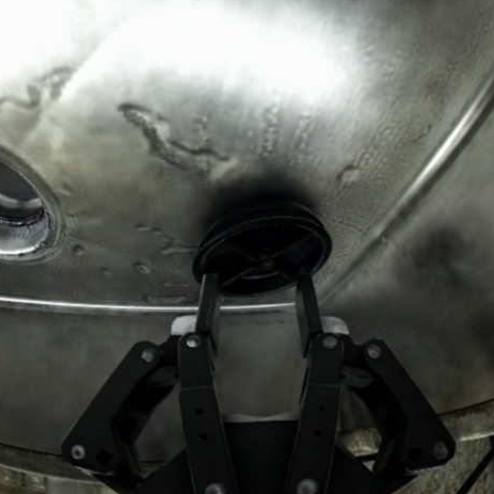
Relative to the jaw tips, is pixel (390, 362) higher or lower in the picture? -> Lower
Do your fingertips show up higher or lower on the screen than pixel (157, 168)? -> Lower
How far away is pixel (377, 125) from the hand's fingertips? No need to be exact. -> 10 centimeters
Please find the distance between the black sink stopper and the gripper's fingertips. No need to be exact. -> 3 centimeters
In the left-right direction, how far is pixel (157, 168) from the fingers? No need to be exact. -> Left 5 centimeters
